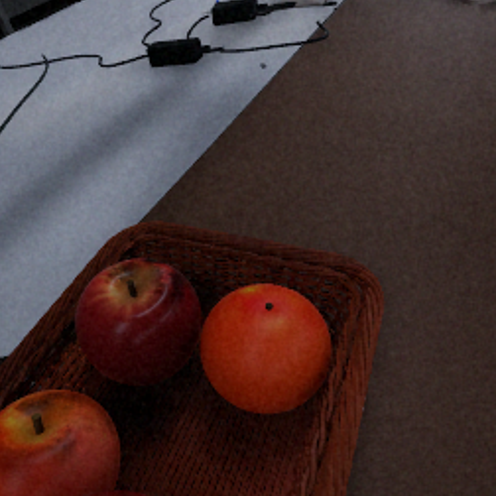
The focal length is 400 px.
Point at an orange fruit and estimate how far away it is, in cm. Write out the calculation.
Pixel: (262, 337)
Endpoints: (265, 283), (265, 413)
Apparent size = 413 - 283 = 130 px
True size ≈ 6.7 cm
Depth = focal length · true size / apparent size = 400 · 6.7 / 130 = 20.6 cm
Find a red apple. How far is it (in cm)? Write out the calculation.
Pixel: (156, 337)
Endpoints: (137, 257), (137, 385)
Apparent size = 385 - 257 = 128 px
True size ≈ 7.1 cm
Depth = focal length · true size / apparent size = 400 · 7.1 / 128 = 22.2 cm
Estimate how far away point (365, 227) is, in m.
0.336
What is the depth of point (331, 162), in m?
0.408
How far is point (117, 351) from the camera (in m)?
0.206
